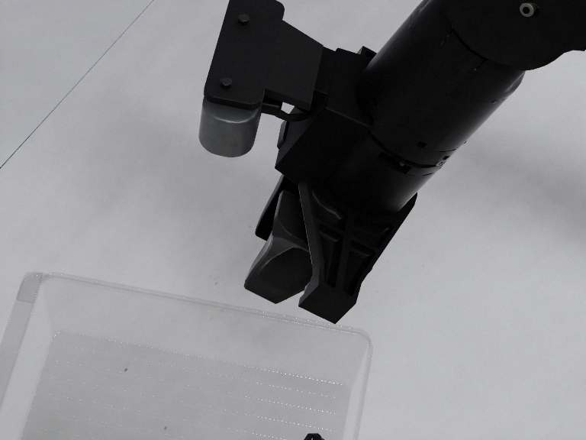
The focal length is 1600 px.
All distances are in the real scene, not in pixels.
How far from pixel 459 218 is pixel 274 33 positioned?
0.303 metres

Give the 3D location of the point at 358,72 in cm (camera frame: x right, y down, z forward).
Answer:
(3.0, -6.8, 73.6)

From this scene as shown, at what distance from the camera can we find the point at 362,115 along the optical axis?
28.32 inches

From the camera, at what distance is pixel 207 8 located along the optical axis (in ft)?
3.558

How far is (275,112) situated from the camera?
2.352 feet

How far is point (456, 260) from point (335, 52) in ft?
0.886

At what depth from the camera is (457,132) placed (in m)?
0.708

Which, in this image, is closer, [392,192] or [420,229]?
[392,192]

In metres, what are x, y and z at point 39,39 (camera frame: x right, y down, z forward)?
(-0.168, -0.120, 1.059)

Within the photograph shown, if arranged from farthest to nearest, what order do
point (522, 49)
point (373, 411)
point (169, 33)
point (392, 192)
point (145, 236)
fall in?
1. point (169, 33)
2. point (145, 236)
3. point (373, 411)
4. point (392, 192)
5. point (522, 49)

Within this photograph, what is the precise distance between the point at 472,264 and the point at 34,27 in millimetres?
334

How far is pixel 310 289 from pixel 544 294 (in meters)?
0.288

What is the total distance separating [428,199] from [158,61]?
0.203 metres

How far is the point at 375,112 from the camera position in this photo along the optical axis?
71.4 cm

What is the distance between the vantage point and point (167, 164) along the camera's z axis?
1.005m

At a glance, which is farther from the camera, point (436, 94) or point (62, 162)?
point (62, 162)

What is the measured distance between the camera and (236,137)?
699 mm

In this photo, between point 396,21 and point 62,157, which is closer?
point 62,157

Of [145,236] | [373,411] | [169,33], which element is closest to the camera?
[373,411]

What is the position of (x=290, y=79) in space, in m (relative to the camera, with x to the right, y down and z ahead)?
(-0.001, -0.063, 0.714)

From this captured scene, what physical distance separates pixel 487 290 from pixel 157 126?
0.235 metres

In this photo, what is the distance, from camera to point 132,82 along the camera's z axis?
1.042 metres

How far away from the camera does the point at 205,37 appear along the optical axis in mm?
1069
